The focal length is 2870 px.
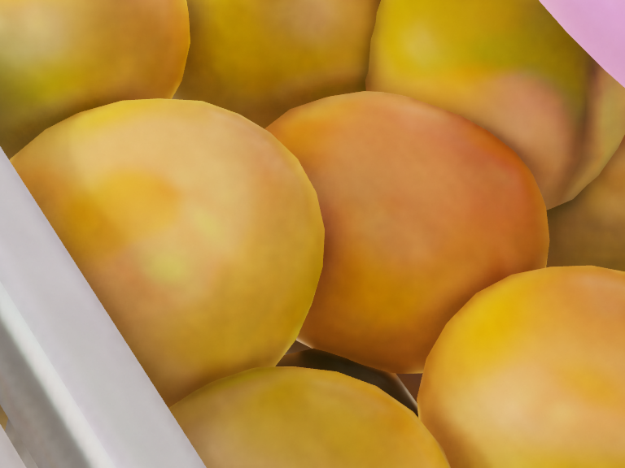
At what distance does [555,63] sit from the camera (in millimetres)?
554

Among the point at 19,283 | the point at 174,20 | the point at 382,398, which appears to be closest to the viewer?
the point at 19,283

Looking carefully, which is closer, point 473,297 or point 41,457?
point 41,457

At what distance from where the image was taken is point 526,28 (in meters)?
0.553

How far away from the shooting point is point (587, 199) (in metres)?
0.571

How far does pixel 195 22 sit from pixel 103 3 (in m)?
0.041

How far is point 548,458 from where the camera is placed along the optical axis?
1.640 feet

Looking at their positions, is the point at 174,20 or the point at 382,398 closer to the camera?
the point at 382,398

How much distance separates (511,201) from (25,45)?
0.318 ft

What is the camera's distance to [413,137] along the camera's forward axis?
1.765 feet

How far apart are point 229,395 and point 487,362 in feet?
0.159

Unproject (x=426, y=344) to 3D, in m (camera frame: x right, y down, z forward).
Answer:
(0.021, 0.021, 0.538)

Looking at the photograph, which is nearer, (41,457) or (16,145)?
(41,457)

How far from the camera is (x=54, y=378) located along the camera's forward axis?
46.1 cm

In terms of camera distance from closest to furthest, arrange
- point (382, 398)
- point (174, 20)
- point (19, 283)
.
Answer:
point (19, 283)
point (382, 398)
point (174, 20)

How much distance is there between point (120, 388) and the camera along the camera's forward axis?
18.13 inches

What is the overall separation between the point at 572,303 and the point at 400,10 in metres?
0.076

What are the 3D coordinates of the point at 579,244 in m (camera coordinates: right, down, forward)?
(0.054, 0.002, 0.574)

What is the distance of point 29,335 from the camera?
18.32 inches

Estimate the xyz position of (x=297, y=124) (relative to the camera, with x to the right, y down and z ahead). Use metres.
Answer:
(-0.003, -0.021, 0.546)

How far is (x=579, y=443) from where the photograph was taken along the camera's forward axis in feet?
1.637

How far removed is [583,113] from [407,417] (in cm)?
8.7
